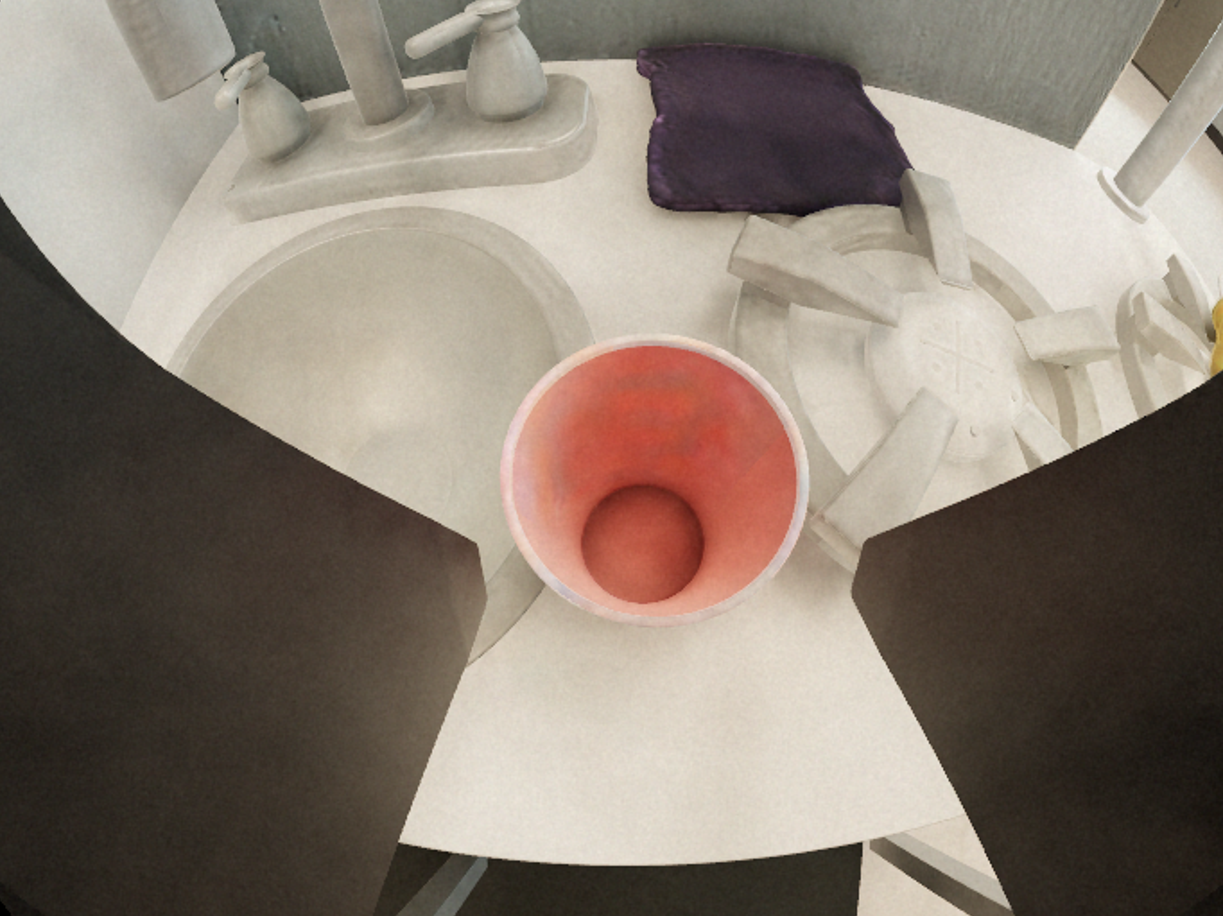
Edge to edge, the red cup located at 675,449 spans 4.3 centimetres.
